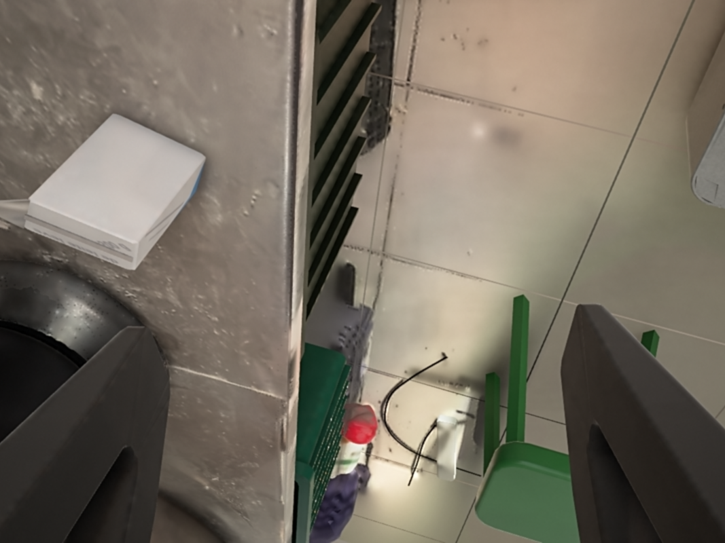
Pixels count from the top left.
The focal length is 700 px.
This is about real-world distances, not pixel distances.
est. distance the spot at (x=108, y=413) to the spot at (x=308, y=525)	118.6cm
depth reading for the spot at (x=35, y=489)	6.5cm
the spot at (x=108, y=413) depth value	8.0cm
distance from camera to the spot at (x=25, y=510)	6.3cm
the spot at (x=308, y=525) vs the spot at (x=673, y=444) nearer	The spot at (x=673, y=444)
